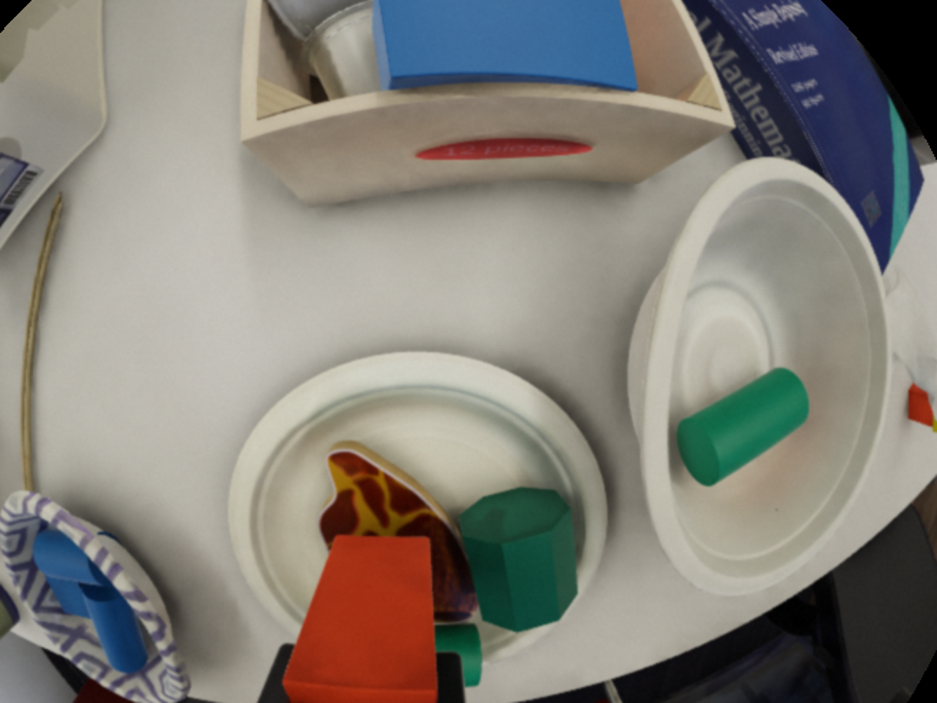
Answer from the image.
<question>how much further does the gripper need to advance to be level with the wooden box at (x=676, y=63)
I need it in millimetres. Format: JSON</question>
<answer>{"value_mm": 27}</answer>
<question>Operator here: in the gripper camera, should I jog up or down to aim at the wooden box at (x=676, y=63)? Format: JSON</question>
<answer>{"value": "up"}</answer>
<question>Hand frame: the long thin tan strip at (x=30, y=344)'s up/down offset from the tool axis? I need it in millimetres. Format: JSON Use signs: + is up.</question>
<answer>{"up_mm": 84}</answer>
<question>Quick one: depth of the long thin tan strip at (x=30, y=344)? I need it in millimetres. Format: JSON</question>
<answer>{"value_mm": 132}</answer>
<question>In this image, how far are the gripper's fingertips from the green cylinder at (x=760, y=418)? I need it in millimetres. Format: JSON</question>
<answer>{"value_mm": 156}</answer>
<question>To grab the wooden box at (x=676, y=63), do I steer left or right? Format: JSON</question>
<answer>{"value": "right"}</answer>
